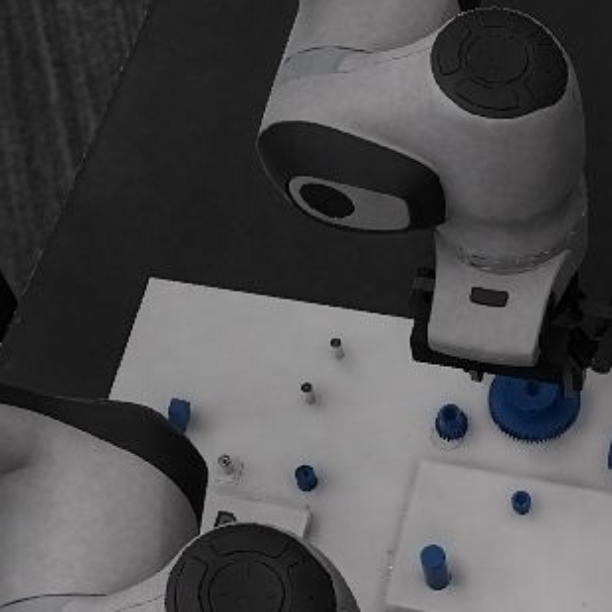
**Question:** Depth of the spot at pixel 4,387 from the viewer? Give it in inches.
**Answer:** 34.7 in.

**Question:** What is the depth value of the spot at pixel 131,500? Give it in inches.
**Answer:** 35.1 in.

**Question:** From this vantage point, how far off is the spot at pixel 482,325? Give it in inches.
**Answer:** 43.7 in.

**Question:** what's the real distance the spot at pixel 48,440 to the spot at pixel 268,492
Give it in inches.
**Answer:** 18.1 in.

**Question:** So how far away from us is the spot at pixel 492,605 in this picture? Give it in inches.
**Answer:** 49.4 in.

**Question:** I'd like the distance from the camera to the spot at pixel 268,492. Give it in inches.
**Answer:** 52.5 in.

